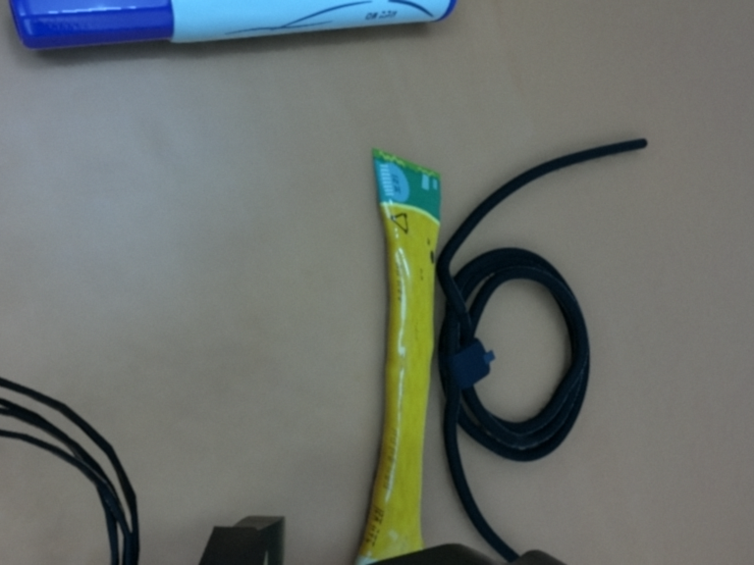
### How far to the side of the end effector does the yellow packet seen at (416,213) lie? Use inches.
right: 1.0 inches

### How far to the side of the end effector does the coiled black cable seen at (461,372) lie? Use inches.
right: 1.6 inches

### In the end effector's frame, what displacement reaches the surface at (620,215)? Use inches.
right: 5.0 inches, up: 3.3 inches, forward: 4.6 inches

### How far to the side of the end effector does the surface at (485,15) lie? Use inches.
right: 2.2 inches

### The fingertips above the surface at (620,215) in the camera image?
no

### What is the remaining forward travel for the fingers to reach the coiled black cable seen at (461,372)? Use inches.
2.1 inches

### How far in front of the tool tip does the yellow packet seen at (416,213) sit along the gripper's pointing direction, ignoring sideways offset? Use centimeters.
5.7 centimeters

